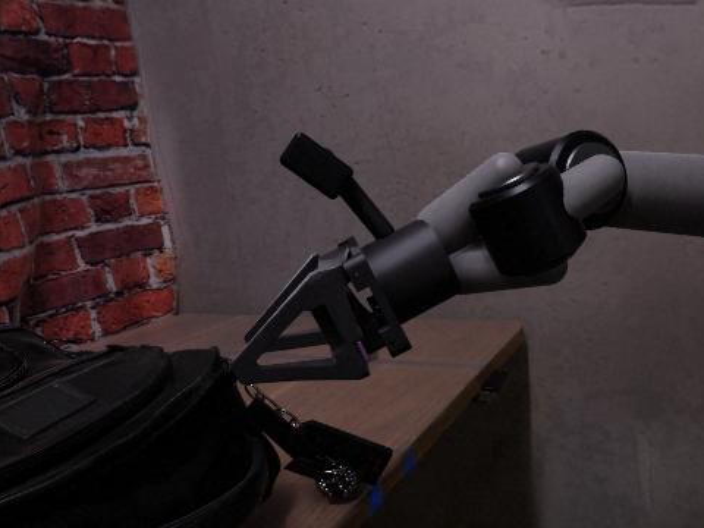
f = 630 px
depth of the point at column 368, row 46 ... 1.056 m.
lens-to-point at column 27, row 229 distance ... 1.063 m.
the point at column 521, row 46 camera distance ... 0.934 m.
